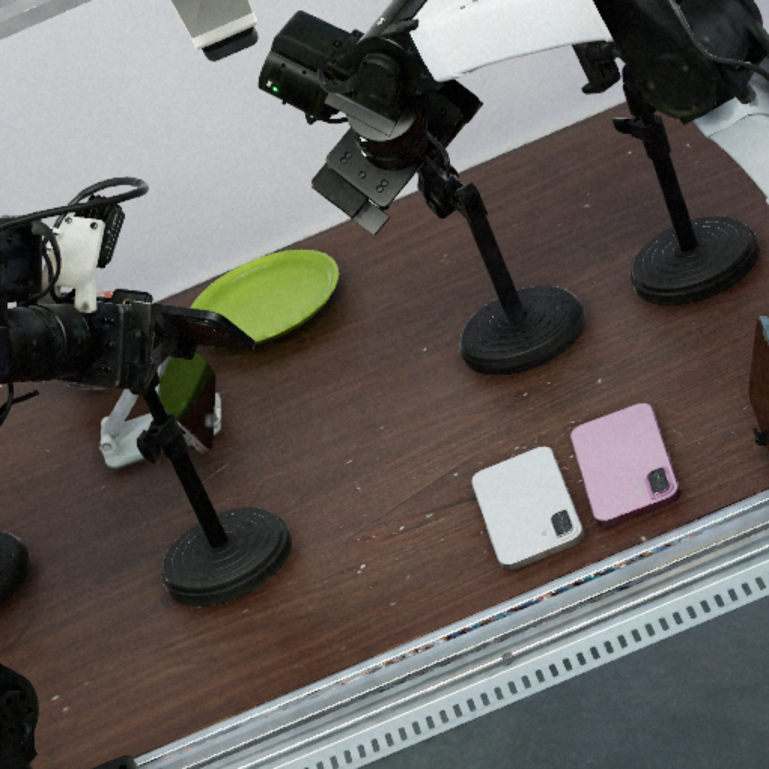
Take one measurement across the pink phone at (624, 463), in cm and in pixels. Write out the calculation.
True span ≈ 7.1 cm
Opposite edges: (582, 478), (666, 450)
Apparent span = sqrt((666 - 582)^2 + (478 - 450)^2) = 89 px
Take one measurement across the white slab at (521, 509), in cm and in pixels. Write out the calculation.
True span ≈ 7.1 cm
Opposite edges: (486, 524), (568, 491)
Apparent span = sqrt((568 - 486)^2 + (524 - 491)^2) = 88 px
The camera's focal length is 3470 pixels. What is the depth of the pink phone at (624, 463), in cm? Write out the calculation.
Distance from the camera = focal length * true span / apparent span = 3470 * 7.1 / 89 = 276.8 cm
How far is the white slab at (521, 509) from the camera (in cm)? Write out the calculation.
Distance from the camera = focal length * true span / apparent span = 3470 * 7.1 / 88 = 280.0 cm
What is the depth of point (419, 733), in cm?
260.7
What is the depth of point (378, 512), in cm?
287.8
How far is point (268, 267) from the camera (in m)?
3.269
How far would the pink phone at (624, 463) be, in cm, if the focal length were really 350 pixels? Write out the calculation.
Distance from the camera = focal length * true span / apparent span = 350 * 7.1 / 89 = 27.9 cm
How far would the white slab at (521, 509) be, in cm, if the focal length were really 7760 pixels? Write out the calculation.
Distance from the camera = focal length * true span / apparent span = 7760 * 7.1 / 88 = 626.1 cm
